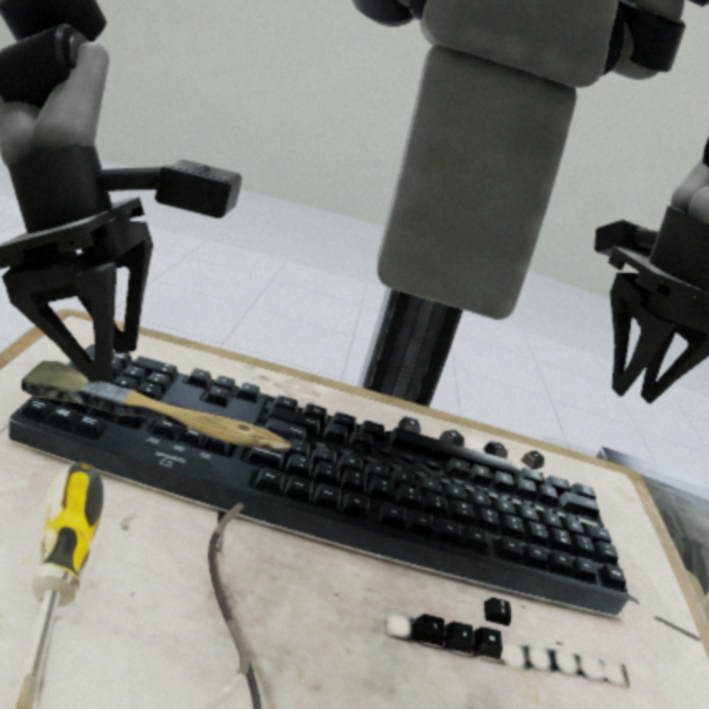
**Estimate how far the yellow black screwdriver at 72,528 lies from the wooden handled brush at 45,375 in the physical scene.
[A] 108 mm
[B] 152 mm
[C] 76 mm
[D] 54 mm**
B

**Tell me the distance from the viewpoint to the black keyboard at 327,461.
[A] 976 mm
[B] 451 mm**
B

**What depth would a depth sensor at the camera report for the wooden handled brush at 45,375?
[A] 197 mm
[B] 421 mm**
B

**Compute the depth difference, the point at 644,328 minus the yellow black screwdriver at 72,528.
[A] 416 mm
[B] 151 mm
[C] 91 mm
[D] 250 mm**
B

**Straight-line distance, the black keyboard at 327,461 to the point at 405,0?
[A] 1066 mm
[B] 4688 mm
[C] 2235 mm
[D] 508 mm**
D

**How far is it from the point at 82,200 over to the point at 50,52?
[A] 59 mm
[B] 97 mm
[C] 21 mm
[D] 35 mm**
B

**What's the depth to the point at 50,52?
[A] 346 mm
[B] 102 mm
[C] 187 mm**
A

